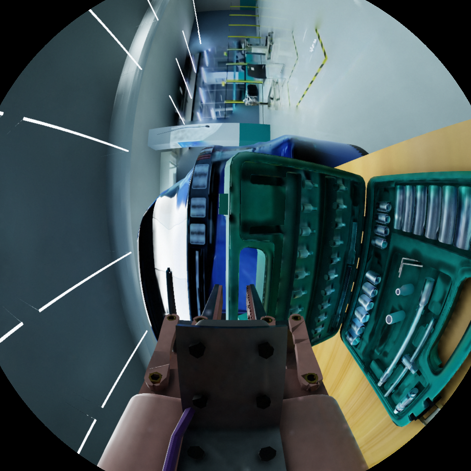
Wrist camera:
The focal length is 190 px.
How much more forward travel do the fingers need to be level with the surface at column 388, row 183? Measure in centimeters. 1.3 cm
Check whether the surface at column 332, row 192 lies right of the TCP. yep
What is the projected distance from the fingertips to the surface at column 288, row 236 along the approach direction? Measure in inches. 1.2 in
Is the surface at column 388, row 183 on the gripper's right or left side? right
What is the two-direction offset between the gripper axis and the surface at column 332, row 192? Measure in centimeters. right 11.7 cm; up 10.0 cm
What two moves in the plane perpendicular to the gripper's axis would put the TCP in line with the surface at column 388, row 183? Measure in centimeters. right 18.2 cm; up 11.6 cm
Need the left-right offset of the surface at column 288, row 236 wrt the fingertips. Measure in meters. right 0.056 m
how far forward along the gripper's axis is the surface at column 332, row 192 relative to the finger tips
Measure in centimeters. 4.7 cm
